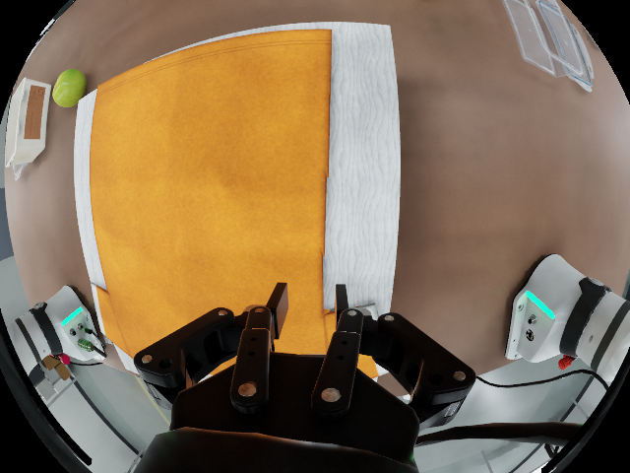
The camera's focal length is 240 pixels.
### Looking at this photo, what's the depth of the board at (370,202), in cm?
18.9 cm

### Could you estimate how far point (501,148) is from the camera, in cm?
25.2 cm

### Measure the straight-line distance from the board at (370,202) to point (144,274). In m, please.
0.252 m

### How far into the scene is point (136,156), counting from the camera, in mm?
186 mm

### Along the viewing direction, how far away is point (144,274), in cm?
21.7 cm

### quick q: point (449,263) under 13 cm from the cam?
no

